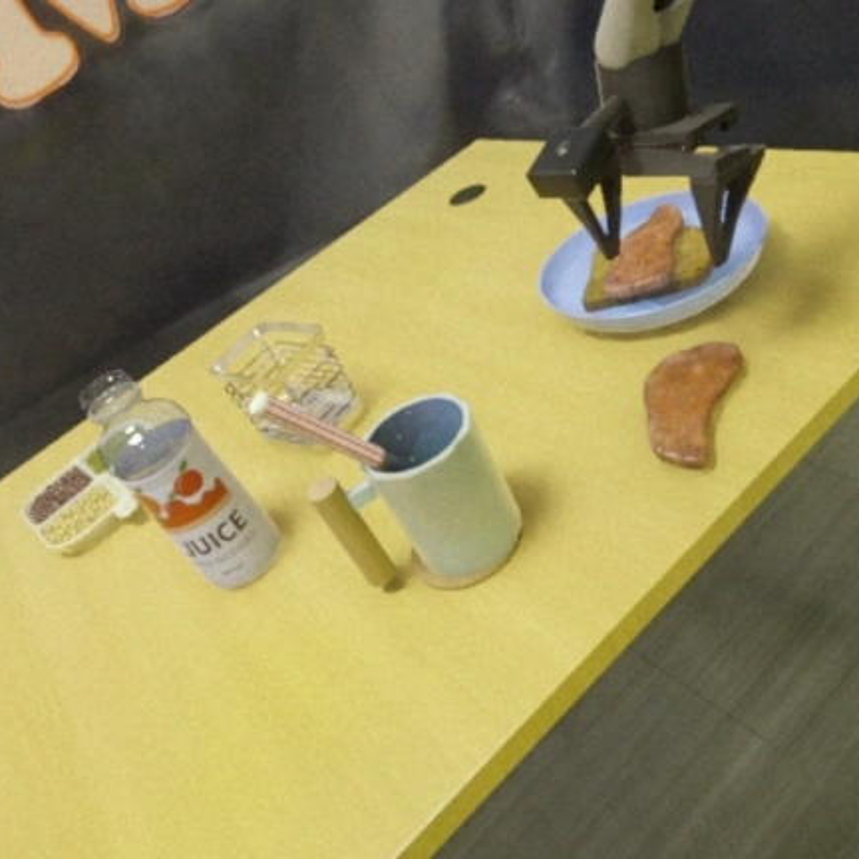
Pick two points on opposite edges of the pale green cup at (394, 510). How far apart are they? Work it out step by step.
Physical size ≈ 11.9 cm
Edge pixels: (338, 539), (494, 461)
Size in the image = √((494 - 338)² + (539 - 461)²) = 174 px
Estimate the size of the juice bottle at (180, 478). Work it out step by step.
Physical size ≈ 19.7 cm
Edge pixels: (92, 381), (264, 570)
Size in the image = √((264 - 92)² + (570 - 381)²) = 256 px
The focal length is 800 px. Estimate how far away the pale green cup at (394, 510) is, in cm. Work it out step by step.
Depth = focal length · physical size / size in the image = 800 · 11.9 / 174 = 54.7 cm
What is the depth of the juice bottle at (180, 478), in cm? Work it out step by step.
Depth = focal length · physical size / size in the image = 800 · 19.7 / 256 = 61.6 cm
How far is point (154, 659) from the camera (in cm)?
63.2
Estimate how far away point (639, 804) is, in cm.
112.9
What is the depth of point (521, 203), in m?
1.01
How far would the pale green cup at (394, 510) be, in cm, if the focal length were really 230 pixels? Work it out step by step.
Depth = focal length · physical size / size in the image = 230 · 11.9 / 174 = 15.7 cm
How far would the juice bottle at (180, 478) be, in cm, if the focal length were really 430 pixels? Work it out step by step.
Depth = focal length · physical size / size in the image = 430 · 19.7 / 256 = 33.1 cm
